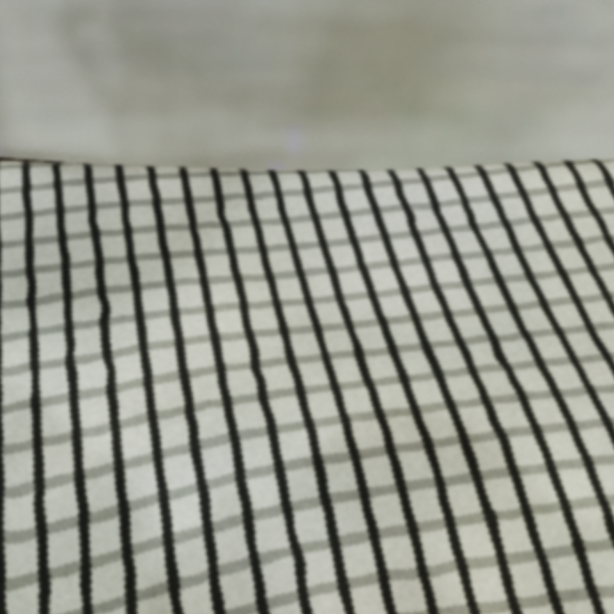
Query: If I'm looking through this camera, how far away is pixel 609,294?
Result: 241 mm
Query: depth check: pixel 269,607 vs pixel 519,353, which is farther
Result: Pixel 519,353
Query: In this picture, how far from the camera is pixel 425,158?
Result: 387 mm
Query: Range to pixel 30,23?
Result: 317 mm
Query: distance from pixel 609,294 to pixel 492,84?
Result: 143 mm
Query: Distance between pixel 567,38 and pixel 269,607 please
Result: 258 mm
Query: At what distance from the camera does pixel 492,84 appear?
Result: 349 mm
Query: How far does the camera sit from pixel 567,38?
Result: 330 mm
